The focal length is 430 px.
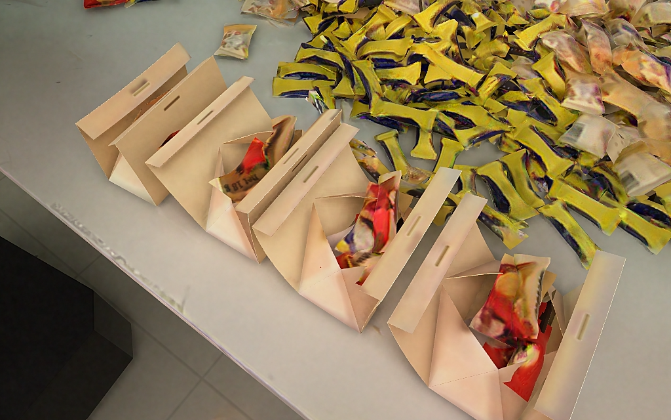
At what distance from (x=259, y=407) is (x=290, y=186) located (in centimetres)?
82.2

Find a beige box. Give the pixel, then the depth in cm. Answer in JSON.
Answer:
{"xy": [324, 186], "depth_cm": 38.1}

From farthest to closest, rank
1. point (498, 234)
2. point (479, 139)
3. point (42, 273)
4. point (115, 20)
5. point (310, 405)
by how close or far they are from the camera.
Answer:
point (42, 273), point (115, 20), point (479, 139), point (498, 234), point (310, 405)

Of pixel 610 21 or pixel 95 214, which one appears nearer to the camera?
pixel 95 214

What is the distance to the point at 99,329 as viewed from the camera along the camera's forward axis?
872 millimetres

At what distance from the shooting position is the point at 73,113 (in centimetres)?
47.6

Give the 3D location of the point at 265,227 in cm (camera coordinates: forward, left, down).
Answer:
(31.6, 5.1, 1.3)

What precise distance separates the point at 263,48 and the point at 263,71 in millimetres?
43

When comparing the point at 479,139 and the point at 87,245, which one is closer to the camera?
the point at 479,139

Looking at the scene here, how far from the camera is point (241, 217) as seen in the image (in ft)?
1.17

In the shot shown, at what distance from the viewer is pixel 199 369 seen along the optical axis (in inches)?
40.94

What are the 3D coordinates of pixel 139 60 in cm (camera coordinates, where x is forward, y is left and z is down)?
(52.7, 23.8, -18.2)

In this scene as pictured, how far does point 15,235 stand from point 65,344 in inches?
23.13

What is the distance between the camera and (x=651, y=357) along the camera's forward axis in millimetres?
342

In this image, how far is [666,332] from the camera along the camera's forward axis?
0.35 metres

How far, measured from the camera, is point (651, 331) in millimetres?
354

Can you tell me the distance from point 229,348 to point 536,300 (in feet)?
0.76

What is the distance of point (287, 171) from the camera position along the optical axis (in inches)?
13.12

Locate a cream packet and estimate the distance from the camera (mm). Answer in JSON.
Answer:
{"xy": [594, 133], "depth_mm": 420}
